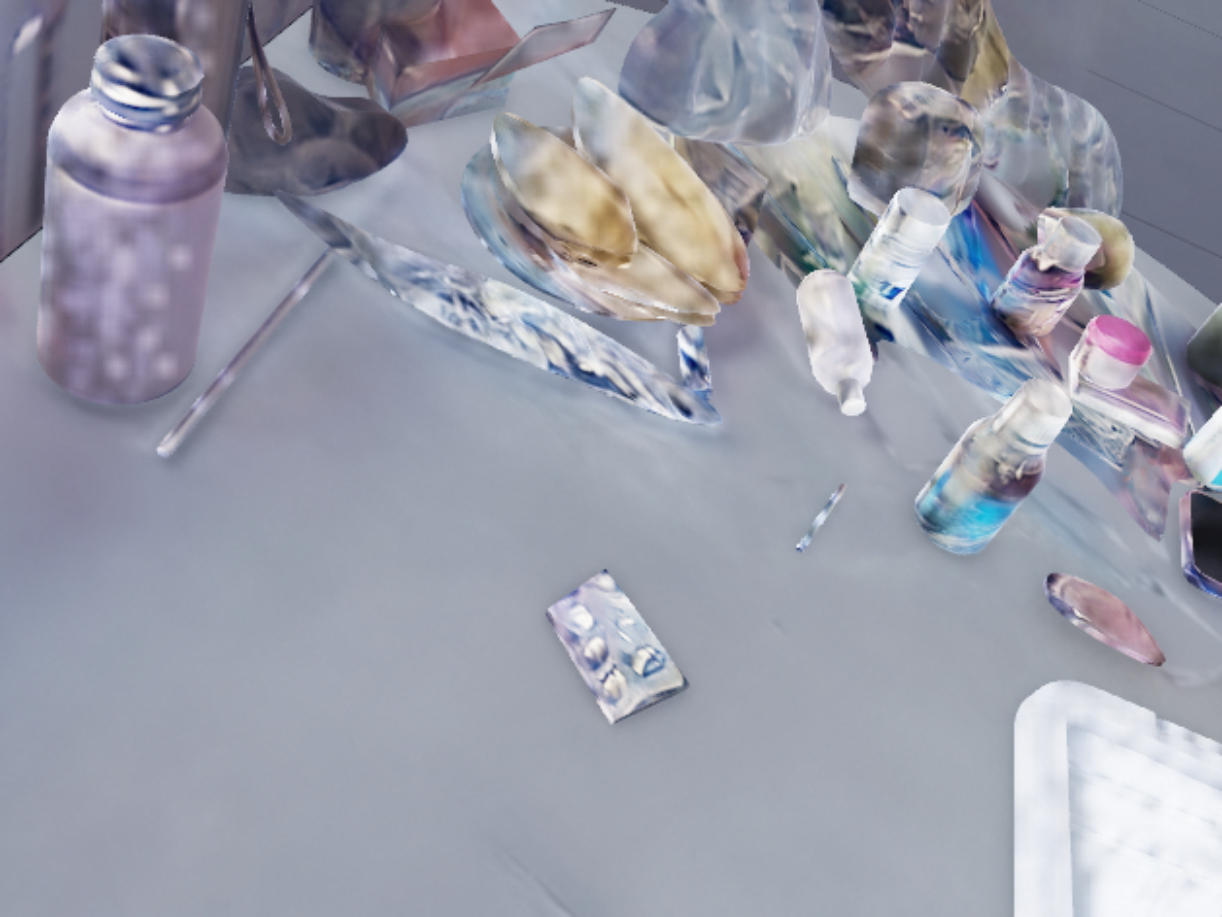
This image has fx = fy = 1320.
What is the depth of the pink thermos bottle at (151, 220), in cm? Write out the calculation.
Physical size ≈ 7.4 cm
Opposite edges: (44, 214), (217, 224)
Apparent size = √((217 - 44)² + (224 - 214)²) = 173 px
Distance = focal length × physical size / apparent size = 1320 × 7.4 / 173 = 56.5 cm
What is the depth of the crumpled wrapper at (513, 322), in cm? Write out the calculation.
Physical size ≈ 24.7 cm
Opposite edges: (322, 240), (714, 408)
Apparent size = √((714 - 322)² + (408 - 240)²) = 426 px
Distance = focal length × physical size / apparent size = 1320 × 24.7 / 426 = 76.5 cm
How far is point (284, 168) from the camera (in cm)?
78.6
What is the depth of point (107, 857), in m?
0.500
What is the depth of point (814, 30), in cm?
95.9
